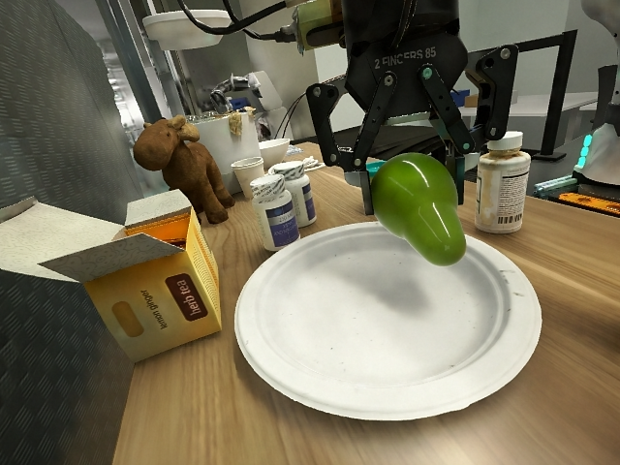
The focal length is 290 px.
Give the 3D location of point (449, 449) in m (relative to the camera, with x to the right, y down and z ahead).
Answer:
(0.067, 0.104, 0.139)

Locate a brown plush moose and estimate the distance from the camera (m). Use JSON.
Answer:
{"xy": [209, 191], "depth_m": 0.448}

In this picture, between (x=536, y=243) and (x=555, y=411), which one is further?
(x=536, y=243)

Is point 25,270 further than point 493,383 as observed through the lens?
Yes

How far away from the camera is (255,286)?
253mm

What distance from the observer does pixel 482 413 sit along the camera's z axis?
151 mm

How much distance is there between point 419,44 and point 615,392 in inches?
8.92

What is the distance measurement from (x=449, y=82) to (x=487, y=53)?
2.6 centimetres

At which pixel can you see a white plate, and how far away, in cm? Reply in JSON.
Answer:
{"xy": [297, 317], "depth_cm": 23.7}

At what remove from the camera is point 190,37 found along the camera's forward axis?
577mm

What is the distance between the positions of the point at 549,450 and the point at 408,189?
5.99 inches

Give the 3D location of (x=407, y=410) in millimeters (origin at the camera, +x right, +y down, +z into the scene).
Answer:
(46, 84, 138)

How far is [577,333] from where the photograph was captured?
181 millimetres

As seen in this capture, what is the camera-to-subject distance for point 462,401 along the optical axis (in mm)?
138

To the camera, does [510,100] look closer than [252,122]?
Yes

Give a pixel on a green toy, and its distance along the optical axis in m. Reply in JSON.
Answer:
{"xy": [409, 203], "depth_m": 0.201}

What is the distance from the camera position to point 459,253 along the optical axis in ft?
0.606

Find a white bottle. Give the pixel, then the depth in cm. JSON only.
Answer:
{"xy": [274, 210], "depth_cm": 32.1}

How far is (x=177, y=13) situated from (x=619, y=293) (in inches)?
24.47

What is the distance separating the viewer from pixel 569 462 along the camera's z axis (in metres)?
0.127

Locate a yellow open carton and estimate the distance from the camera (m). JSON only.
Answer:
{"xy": [142, 268], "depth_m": 0.201}

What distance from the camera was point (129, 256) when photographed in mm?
186
